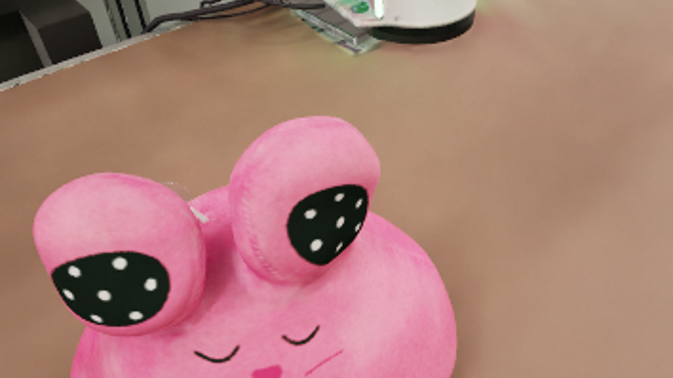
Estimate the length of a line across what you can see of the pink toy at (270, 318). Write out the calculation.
True span ≈ 18.1 cm
Edge pixels: (70, 374), (438, 273)
Apparent span = √((438 − 70)² + (374 − 273)²) = 382 px
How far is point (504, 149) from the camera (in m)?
0.516
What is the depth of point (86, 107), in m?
0.588
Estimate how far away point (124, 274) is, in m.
0.199
